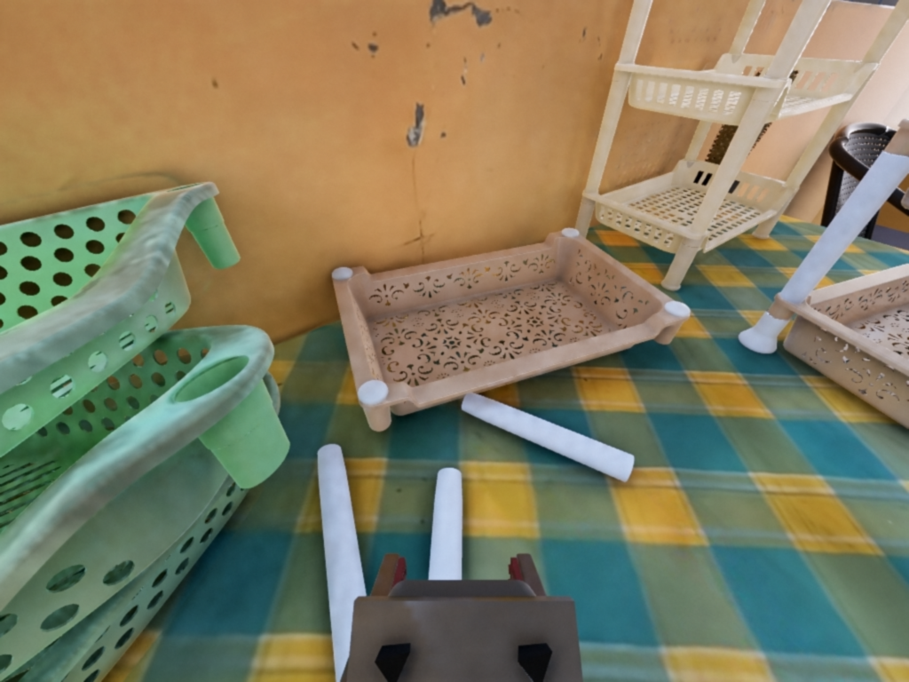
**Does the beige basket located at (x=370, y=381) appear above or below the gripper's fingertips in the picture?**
In the picture, the beige basket located at (x=370, y=381) is above the gripper's fingertips.

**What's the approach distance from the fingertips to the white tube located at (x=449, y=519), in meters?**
About 0.07 meters, forward only.

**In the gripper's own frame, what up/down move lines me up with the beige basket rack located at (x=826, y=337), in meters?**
Move 0.08 meters up.

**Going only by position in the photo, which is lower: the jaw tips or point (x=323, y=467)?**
The jaw tips are lower in the photo.

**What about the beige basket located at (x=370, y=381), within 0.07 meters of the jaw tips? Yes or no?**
no

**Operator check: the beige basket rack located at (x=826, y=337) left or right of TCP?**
Right, no doubt.

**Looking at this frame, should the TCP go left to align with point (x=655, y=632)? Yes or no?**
no

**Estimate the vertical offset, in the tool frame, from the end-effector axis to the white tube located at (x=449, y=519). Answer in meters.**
Move 0.02 meters down.

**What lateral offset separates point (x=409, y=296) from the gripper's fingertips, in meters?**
0.05 meters to the left, approximately.

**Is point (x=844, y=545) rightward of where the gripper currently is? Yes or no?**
yes

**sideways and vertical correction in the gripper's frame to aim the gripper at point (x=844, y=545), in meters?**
It's 0.23 meters to the right and 0.04 meters down in the gripper's frame.

